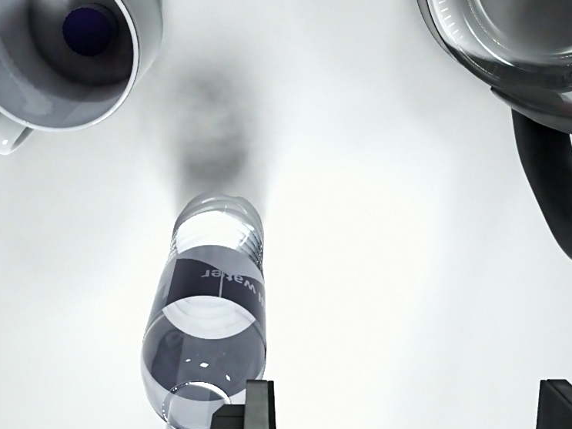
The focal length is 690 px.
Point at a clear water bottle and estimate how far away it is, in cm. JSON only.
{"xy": [224, 316], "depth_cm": 32.5}
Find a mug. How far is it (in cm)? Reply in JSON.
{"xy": [44, 86], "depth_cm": 40.9}
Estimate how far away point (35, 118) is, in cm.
36.3
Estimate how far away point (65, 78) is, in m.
0.44
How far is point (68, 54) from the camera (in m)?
0.44
